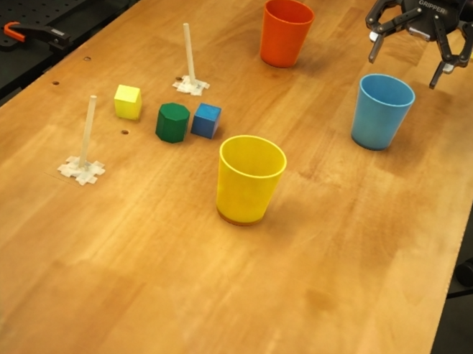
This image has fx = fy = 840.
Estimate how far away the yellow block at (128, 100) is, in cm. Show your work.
Actual size ≈ 4.3 cm
Edges: (125, 118), (131, 87)
Size in the image = √((131 - 125)² + (118 - 87)²) = 32 px
Distance from the camera = focal length · actual size / size in the image = 840 · 4.3 / 32 = 112.9 cm
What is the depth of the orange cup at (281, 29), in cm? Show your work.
Actual size ≈ 10.7 cm
Edges: (267, 63), (294, 0)
Size in the image = √((294 - 267)² + (63 - 0)²) = 69 px
Distance from the camera = focal length · actual size / size in the image = 840 · 10.7 / 69 = 130.3 cm
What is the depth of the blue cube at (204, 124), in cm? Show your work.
Actual size ≈ 4.4 cm
Edges: (201, 136), (210, 105)
Size in the image = √((210 - 201)² + (136 - 105)²) = 32 px
Distance from the camera = focal length · actual size / size in the image = 840 · 4.4 / 32 = 115.5 cm
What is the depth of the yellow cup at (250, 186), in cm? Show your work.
Actual size ≈ 10.6 cm
Edges: (248, 226), (254, 136)
Size in the image = √((254 - 248)² + (226 - 136)²) = 90 px
Distance from the camera = focal length · actual size / size in the image = 840 · 10.6 / 90 = 98.9 cm
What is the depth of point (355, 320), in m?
0.905
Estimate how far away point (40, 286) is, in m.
0.848
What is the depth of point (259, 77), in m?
1.251
